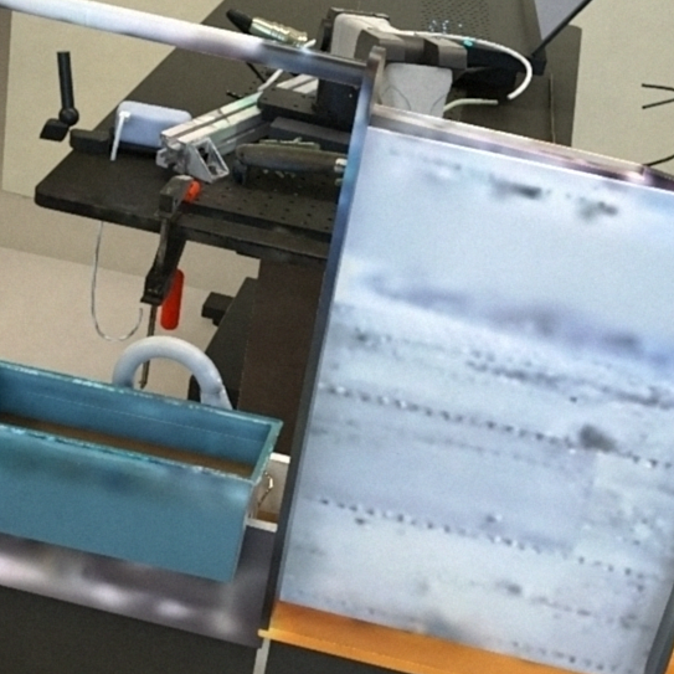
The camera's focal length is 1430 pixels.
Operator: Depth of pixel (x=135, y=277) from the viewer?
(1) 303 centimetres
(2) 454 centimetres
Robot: (1) 303 centimetres
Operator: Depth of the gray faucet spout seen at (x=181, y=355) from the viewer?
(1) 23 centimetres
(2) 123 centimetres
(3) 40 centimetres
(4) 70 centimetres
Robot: (2) 123 centimetres
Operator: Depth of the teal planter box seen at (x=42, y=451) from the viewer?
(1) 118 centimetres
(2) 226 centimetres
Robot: (1) 118 centimetres
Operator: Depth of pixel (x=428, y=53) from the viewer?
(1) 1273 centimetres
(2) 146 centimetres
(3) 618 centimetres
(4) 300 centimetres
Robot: (2) 146 centimetres
